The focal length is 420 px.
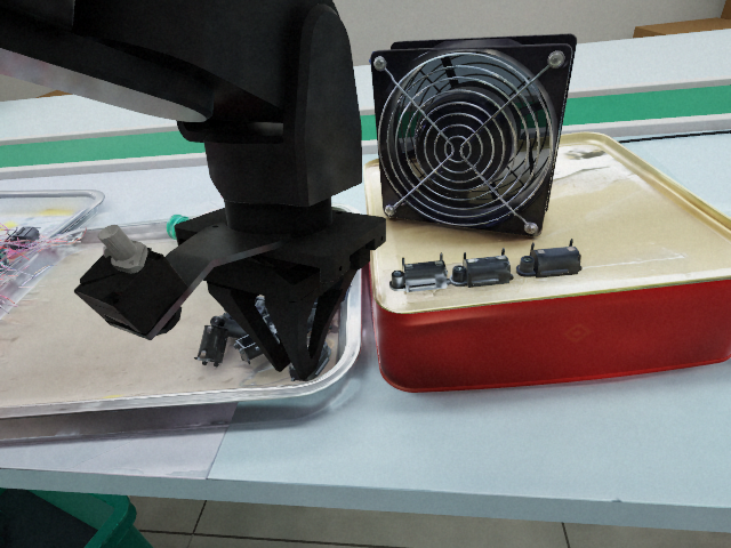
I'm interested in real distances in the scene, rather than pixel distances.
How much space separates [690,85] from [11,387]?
97.7 centimetres

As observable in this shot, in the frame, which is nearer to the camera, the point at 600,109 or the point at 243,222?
the point at 243,222

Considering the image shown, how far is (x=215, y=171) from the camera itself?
193mm

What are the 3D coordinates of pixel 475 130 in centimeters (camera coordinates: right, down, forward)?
(7.1, -9.2, 26.9)

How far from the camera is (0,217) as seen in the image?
54.8 centimetres

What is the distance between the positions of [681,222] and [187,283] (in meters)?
0.315

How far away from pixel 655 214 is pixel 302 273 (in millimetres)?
258

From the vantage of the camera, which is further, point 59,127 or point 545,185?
point 59,127

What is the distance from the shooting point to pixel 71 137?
0.860m

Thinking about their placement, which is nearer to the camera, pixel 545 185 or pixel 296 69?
pixel 296 69

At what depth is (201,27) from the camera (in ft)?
0.437

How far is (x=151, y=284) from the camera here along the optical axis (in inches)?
5.99

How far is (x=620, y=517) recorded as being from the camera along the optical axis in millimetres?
217

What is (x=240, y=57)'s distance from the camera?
5.86 inches

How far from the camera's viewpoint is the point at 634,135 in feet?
1.882

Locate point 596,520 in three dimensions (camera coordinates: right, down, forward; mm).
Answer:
(122, 129, 221)

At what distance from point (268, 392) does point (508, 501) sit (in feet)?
0.483
